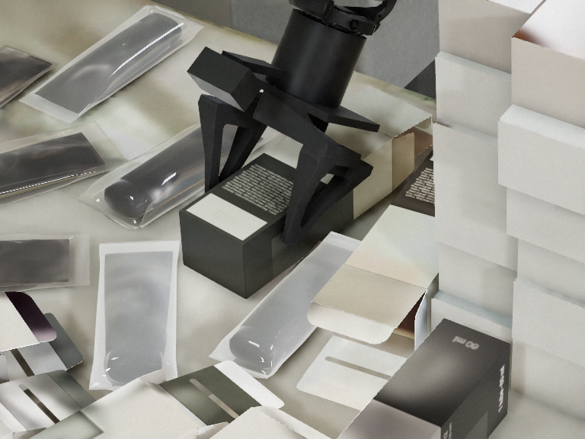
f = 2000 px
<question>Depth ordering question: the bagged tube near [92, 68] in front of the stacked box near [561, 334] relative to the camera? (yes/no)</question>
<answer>no</answer>
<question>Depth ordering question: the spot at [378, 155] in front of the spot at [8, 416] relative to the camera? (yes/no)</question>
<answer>no</answer>
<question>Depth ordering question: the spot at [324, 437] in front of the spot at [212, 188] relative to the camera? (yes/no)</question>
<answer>yes</answer>
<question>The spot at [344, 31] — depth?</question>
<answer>Roughly 1.40 m.</answer>
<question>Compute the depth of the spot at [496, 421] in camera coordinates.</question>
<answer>That's 1.31 m.</answer>
